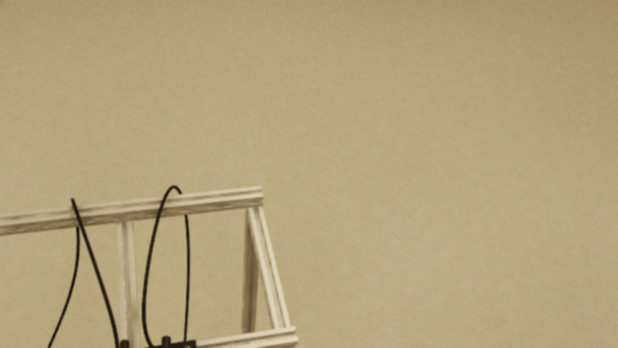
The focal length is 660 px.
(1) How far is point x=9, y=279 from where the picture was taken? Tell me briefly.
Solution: Depth: 1.60 m.
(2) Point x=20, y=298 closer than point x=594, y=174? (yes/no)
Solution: yes
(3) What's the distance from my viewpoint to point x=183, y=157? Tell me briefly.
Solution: The depth is 1.94 m.
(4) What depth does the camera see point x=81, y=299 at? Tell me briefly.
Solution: Depth: 1.58 m.
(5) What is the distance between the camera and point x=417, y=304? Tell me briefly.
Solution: That's 1.65 m.
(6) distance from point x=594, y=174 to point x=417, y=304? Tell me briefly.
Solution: Just about 0.79 m.
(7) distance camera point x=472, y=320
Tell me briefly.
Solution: 1.64 m from the camera.
